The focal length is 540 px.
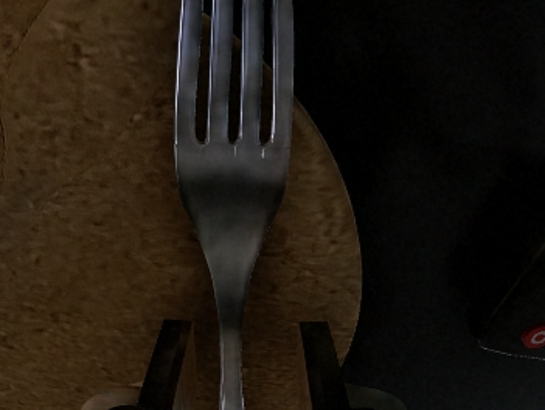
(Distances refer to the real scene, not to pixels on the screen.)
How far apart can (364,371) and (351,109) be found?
0.088 meters

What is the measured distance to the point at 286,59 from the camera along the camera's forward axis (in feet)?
0.300

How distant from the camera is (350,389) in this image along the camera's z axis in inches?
4.18

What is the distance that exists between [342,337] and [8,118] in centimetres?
9.9

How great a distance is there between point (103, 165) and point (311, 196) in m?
0.045

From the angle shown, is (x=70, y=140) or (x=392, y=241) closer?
(x=70, y=140)

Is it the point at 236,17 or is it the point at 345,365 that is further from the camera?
the point at 345,365

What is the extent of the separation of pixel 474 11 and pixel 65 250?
0.108 metres

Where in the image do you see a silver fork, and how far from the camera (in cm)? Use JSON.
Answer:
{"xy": [232, 188], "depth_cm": 11.3}

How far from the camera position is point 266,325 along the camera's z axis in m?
0.137

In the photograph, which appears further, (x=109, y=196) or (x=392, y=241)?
(x=392, y=241)

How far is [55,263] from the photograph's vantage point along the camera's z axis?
0.124 meters

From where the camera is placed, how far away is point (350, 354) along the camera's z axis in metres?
0.159

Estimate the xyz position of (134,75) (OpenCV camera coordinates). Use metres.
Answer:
(-0.027, -0.025, 0.101)

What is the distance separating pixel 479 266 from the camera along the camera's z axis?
0.142m

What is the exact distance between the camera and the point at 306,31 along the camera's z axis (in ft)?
0.352

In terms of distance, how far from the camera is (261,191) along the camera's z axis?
0.113 m

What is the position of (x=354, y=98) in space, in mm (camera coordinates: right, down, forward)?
(18, -23, 115)
